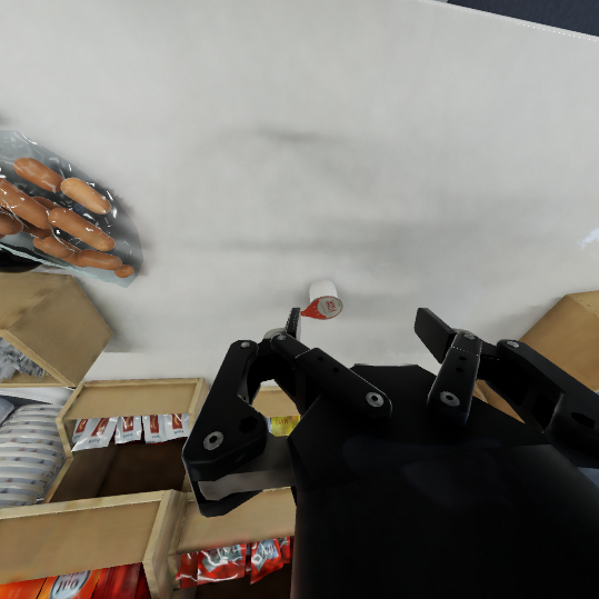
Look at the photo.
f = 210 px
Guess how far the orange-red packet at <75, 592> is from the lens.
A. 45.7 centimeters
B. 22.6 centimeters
B
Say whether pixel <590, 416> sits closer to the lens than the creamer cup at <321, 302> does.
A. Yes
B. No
A
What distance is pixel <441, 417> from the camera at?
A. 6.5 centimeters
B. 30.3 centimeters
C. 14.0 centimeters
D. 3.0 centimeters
A
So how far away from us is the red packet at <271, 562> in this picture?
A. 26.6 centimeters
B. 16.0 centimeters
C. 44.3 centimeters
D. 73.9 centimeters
A
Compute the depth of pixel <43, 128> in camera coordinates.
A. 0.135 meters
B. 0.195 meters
A
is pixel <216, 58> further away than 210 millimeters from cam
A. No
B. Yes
A
